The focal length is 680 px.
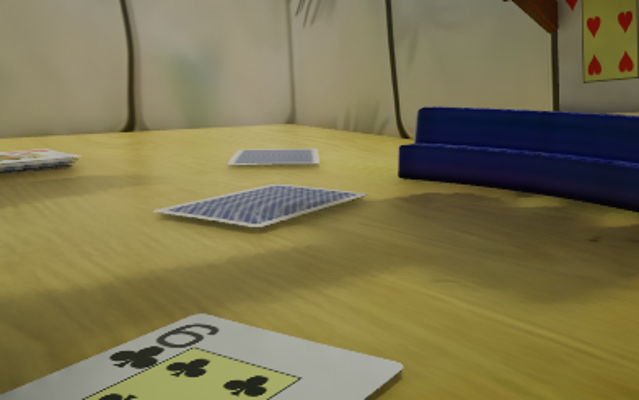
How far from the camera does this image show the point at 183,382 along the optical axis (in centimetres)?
14.2

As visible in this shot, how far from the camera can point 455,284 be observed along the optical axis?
20.4cm

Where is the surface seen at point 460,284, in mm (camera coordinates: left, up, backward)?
(-43, -26, -204)

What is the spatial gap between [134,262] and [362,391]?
125mm

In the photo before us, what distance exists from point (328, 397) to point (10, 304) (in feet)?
0.356

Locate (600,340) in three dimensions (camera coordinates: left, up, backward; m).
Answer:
(-0.068, -0.034, -0.160)

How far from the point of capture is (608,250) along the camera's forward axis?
23.8 cm

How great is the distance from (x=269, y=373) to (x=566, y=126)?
0.828 feet

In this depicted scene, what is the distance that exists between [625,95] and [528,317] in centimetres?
19.0

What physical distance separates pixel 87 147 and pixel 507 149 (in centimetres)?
36.9

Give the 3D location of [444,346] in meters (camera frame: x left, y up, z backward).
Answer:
(-0.029, -0.035, -0.159)

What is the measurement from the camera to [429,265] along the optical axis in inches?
8.85

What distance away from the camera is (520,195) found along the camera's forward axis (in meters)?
0.347

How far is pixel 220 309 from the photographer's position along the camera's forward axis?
0.188m

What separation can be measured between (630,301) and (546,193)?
0.160 meters

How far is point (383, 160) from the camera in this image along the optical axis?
485 mm

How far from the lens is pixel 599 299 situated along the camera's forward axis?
18.8 centimetres

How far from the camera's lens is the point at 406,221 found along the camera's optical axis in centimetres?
29.1

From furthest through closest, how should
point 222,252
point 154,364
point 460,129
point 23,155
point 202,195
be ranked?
point 23,155 → point 460,129 → point 202,195 → point 222,252 → point 154,364

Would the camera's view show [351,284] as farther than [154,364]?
Yes

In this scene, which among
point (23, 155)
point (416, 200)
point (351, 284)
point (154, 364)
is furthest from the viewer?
point (23, 155)

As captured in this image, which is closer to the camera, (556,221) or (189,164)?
(556,221)
